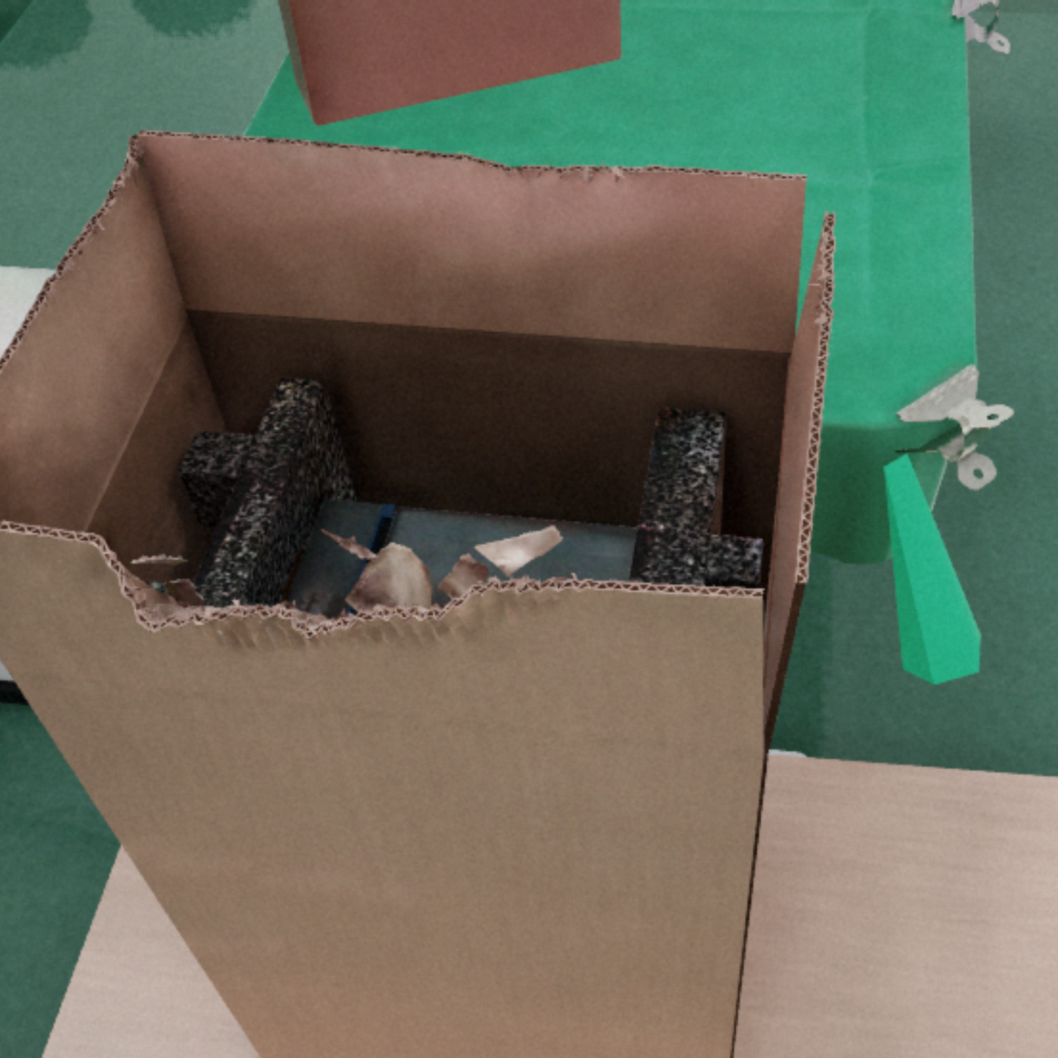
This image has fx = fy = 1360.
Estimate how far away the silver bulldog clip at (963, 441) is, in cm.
97.0
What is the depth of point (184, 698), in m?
0.72
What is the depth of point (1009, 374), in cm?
200.0
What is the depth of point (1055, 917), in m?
1.26
